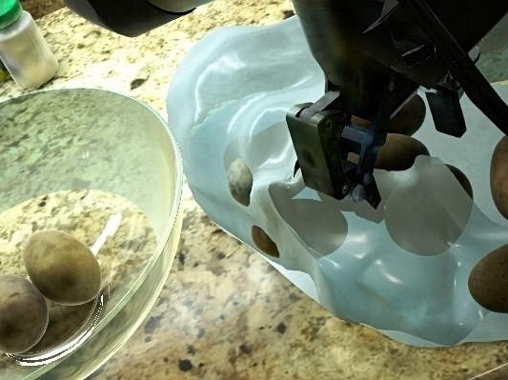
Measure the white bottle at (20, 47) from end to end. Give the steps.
True span ≈ 7.0 cm
Endpoints: (8, 25), (42, 84)
Apparent span = sqrt((42 - 8)^2 + (84 - 25)^2) = 68 px
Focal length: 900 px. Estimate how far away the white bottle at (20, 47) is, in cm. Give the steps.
Depth = focal length * true span / apparent span = 900 * 7.0 / 68 = 92.6 cm
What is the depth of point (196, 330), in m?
0.631
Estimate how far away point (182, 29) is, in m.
0.902
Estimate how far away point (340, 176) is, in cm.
52.8
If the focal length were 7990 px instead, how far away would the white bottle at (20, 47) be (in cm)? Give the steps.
Depth = focal length * true span / apparent span = 7990 * 7.0 / 68 = 822.5 cm
